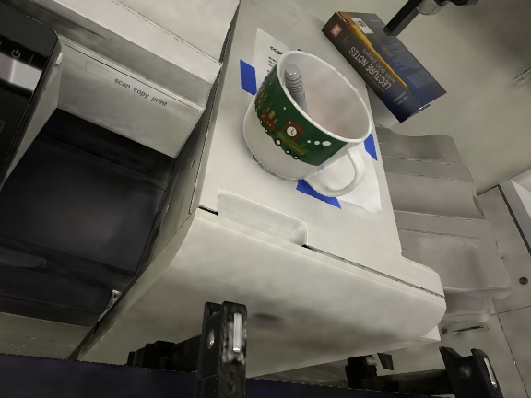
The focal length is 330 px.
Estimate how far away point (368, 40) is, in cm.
62.9
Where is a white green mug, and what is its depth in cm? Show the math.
Pixel: (329, 102)
Opposite edges: (288, 178), (341, 73)
Size in pixels = √((341 - 288)² + (178 - 73)²) = 118 px
Actual size ≈ 13.5 cm
Depth = focal length · actual size / size in pixels = 330 · 13.5 / 118 = 37.8 cm
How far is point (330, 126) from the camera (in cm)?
40.3
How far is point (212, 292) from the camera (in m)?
0.36
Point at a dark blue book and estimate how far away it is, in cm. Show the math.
Pixel: (379, 57)
Opposite edges: (340, 11), (424, 108)
Size in pixels = √((424 - 340)² + (108 - 11)²) = 128 px
Actual size ≈ 24.3 cm
Depth = focal length · actual size / size in pixels = 330 · 24.3 / 128 = 62.6 cm
